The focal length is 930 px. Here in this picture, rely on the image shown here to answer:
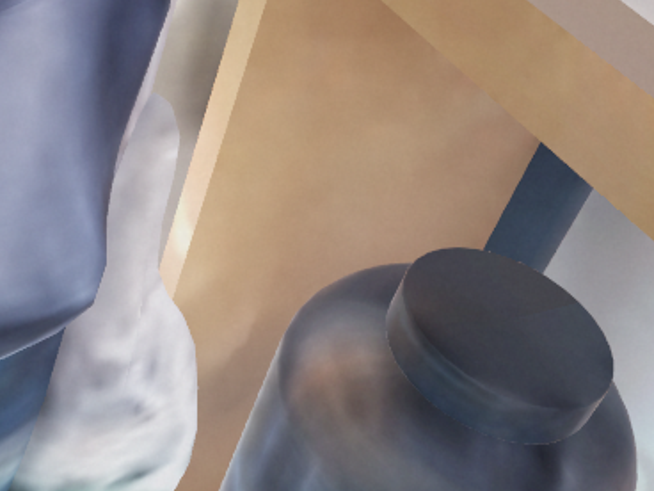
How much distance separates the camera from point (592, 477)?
0.447 metres

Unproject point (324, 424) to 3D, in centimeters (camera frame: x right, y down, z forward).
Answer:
(-0.1, 8.4, 44.0)

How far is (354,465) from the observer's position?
1.400ft

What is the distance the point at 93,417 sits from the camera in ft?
1.466

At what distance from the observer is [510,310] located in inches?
18.72

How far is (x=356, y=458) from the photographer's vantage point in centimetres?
42.7

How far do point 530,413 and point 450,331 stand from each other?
0.054 m

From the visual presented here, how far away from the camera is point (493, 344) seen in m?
0.448

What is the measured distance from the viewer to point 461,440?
43.2 centimetres

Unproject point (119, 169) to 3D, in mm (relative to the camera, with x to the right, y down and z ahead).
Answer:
(-82, -30, 378)

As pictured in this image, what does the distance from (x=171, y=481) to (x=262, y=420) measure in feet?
0.246

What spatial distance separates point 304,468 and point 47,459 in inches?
4.82

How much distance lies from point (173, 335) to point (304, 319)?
0.071m

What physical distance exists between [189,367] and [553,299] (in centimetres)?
19.7

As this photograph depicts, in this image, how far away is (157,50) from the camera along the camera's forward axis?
0.355 metres

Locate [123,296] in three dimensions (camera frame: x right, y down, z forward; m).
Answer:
(-0.087, 0.022, 0.407)

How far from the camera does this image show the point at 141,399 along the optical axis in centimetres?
45.8
